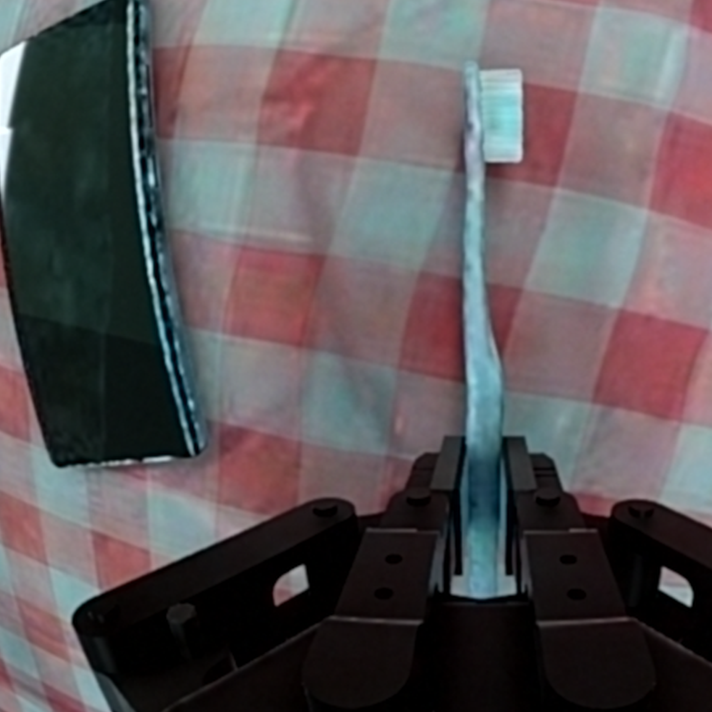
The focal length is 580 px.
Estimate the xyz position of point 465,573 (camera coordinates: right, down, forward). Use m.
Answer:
(0.036, 0.076, 0.188)

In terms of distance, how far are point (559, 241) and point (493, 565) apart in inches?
3.73

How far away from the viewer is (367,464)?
187mm

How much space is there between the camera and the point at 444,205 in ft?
0.535

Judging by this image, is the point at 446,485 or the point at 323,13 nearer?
the point at 446,485

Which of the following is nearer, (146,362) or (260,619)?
(260,619)

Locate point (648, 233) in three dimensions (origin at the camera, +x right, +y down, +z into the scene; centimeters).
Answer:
(8.4, -3.7, 15.1)

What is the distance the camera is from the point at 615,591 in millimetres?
67

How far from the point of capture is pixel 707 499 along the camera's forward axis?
0.535ft

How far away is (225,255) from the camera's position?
182mm

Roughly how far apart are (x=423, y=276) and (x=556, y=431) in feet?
0.207

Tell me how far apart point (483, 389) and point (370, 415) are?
5.3cm

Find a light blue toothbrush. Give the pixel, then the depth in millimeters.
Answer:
(493,99), 122 millimeters

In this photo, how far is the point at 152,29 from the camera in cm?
17.2

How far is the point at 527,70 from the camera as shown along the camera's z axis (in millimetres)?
149

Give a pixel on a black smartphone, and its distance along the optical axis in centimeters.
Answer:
(89,81), 17.1 centimeters

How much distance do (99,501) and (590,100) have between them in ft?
0.748

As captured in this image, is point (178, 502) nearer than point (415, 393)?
No

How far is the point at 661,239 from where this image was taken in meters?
0.150
